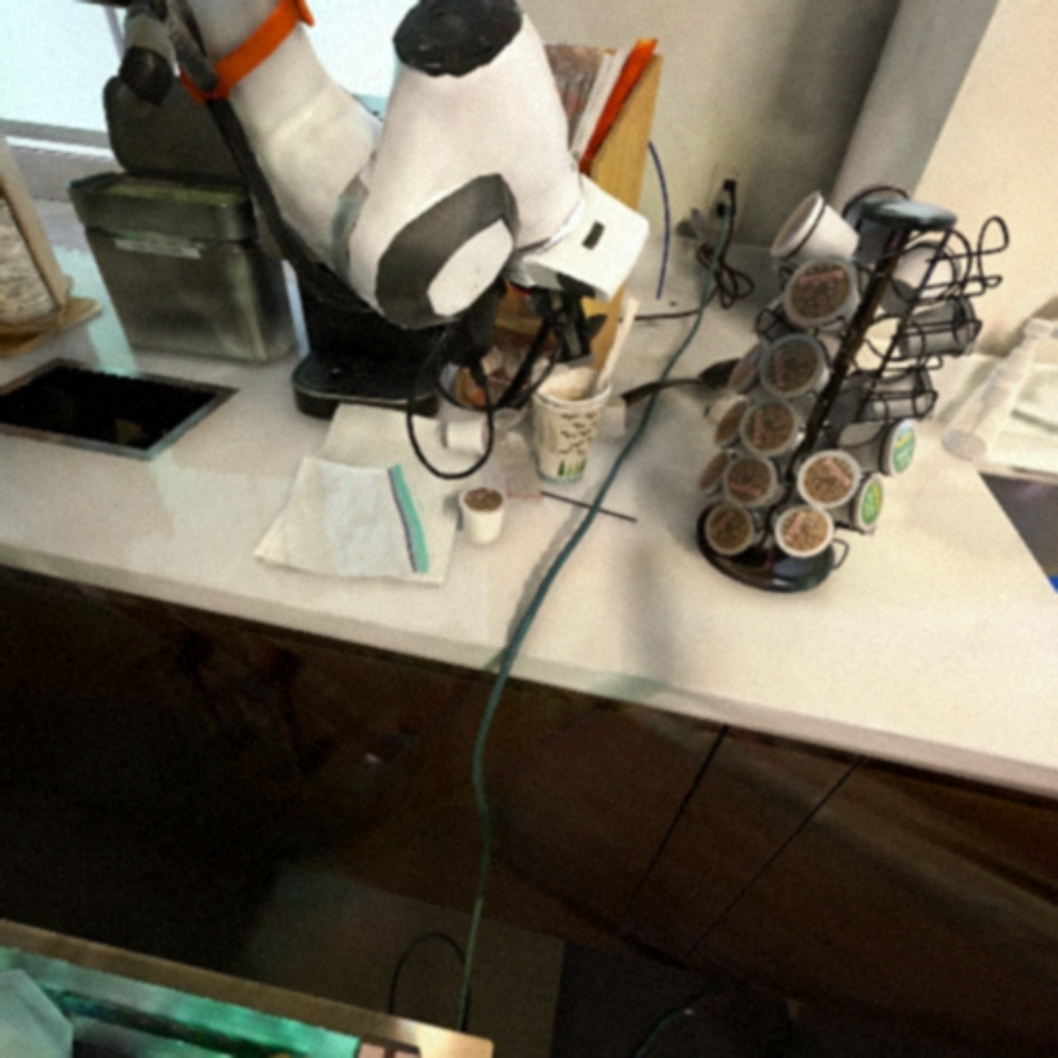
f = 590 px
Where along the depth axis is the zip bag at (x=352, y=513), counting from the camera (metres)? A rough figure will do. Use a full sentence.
From where the picture was taken, the zip bag at (x=352, y=513) is about 0.63 meters away.
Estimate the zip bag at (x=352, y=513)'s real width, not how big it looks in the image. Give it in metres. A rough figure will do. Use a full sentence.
The zip bag at (x=352, y=513) measures 0.13 meters across.
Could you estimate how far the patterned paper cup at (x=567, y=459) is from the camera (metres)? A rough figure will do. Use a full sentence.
Along the camera's viewing axis, the patterned paper cup at (x=567, y=459) is 0.68 meters out.
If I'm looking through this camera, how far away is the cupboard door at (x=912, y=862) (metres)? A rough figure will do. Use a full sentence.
The camera's distance to the cupboard door at (x=912, y=862) comes out to 0.63 meters.
